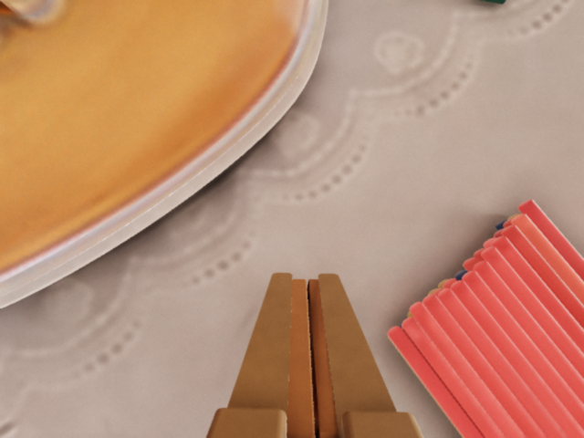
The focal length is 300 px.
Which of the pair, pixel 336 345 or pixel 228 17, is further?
pixel 228 17

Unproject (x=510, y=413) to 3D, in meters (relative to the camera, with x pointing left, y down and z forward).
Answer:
(-0.069, 0.061, 0.095)

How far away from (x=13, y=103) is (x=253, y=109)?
0.061m

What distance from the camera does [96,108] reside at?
0.078 meters

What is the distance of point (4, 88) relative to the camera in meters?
0.074

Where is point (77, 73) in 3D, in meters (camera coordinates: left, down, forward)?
(0.054, -0.037, 0.076)

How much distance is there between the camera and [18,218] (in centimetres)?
8.1

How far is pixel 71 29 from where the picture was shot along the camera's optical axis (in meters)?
0.075

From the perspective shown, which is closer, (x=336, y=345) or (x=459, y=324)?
(x=336, y=345)

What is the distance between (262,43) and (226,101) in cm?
2.0

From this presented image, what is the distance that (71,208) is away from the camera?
8.5 centimetres

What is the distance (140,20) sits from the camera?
3.04 inches

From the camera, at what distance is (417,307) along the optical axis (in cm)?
9.9

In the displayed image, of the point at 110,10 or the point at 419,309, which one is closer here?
the point at 110,10

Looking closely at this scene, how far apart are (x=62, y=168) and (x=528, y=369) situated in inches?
5.87

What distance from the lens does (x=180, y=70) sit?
3.19 inches
